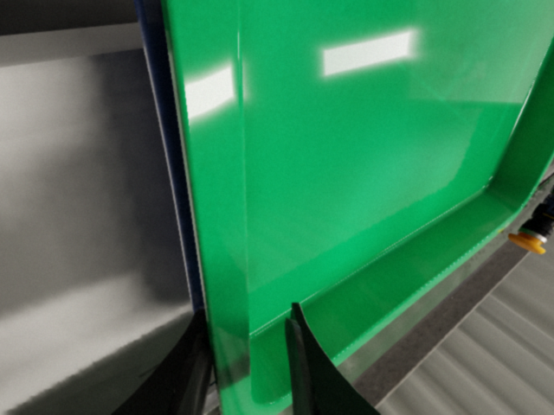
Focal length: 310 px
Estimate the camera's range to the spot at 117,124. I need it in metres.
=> 0.098 m
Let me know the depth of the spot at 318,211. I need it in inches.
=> 5.8 in
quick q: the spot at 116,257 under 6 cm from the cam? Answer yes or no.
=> no
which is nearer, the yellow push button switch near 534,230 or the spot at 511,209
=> the spot at 511,209
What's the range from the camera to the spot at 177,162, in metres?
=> 0.081 m
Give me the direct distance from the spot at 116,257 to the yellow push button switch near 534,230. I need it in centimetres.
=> 44.6 cm
